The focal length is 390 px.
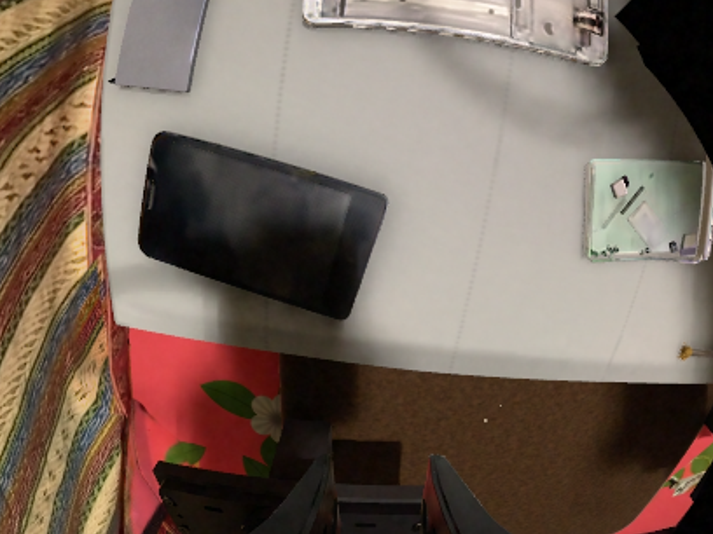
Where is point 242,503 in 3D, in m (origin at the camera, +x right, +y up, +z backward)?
(-0.081, -0.160, -0.224)

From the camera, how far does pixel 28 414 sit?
0.247 m

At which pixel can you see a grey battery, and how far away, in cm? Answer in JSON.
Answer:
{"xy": [166, 54], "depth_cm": 14.4}

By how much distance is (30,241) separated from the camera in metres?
0.245

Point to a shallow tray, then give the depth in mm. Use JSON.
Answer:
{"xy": [689, 191], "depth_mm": 149}

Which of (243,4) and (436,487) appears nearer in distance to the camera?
(436,487)

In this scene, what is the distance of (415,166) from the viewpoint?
0.527 ft

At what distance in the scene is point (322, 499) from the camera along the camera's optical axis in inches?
2.87

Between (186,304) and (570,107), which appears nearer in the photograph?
(570,107)

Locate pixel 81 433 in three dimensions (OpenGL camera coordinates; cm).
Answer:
(-30.9, -18.0, -33.0)

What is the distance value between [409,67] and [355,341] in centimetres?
12.9

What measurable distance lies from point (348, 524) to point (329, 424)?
10.8 cm

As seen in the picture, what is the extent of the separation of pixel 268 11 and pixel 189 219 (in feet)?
0.320

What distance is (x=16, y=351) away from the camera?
0.770 feet

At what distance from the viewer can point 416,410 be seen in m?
0.322

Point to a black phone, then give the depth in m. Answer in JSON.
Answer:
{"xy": [320, 241], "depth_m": 0.161}

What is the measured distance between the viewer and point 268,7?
5.54 inches

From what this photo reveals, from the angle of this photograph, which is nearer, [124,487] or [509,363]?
[509,363]

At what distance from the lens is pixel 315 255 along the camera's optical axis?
6.42 inches

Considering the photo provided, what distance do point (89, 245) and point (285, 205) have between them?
29.2 cm
